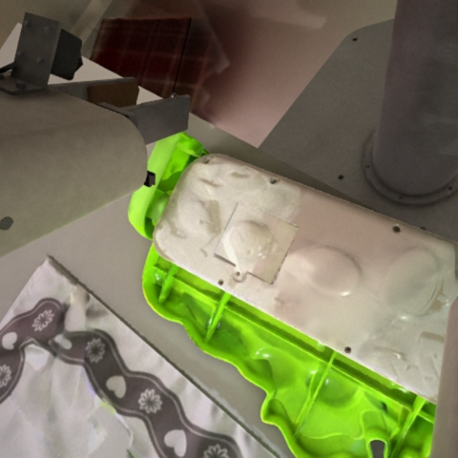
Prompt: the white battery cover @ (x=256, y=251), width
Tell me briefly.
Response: Roughly 0.055 m.

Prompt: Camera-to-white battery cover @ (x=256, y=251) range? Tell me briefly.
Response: Roughly 0.280 m.

